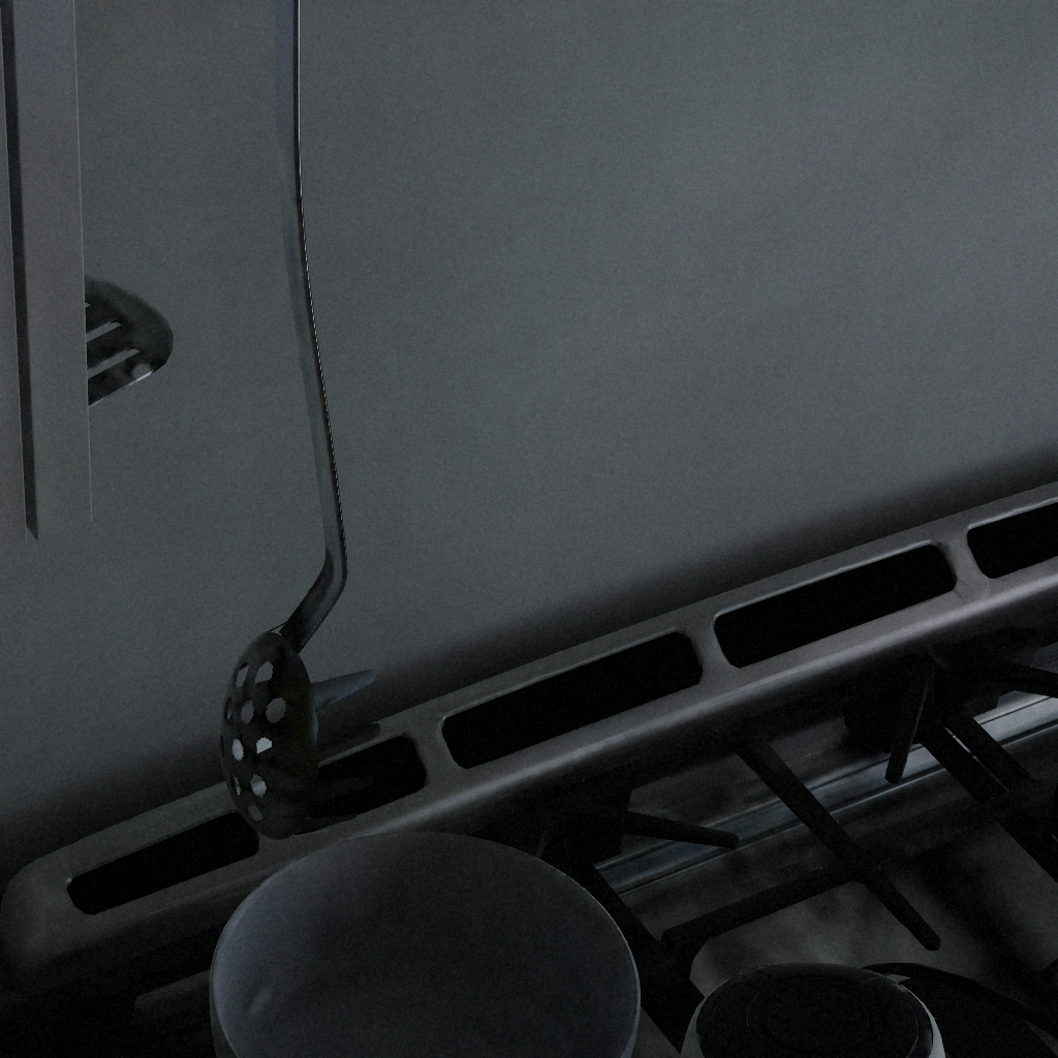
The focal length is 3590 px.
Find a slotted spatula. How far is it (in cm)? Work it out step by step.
Pixel: (113, 307)
Endpoints: (91, 340), (173, 338)
Size in pixels = sqrt((173 - 91)**2 + (340 - 338)**2) = 82 px
True size ~ 3.0 cm
Depth = focal length * true size / size in pixels = 3590 * 3.0 / 82 = 131.3 cm
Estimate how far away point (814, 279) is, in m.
1.688
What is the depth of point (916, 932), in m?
1.607
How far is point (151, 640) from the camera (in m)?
1.597
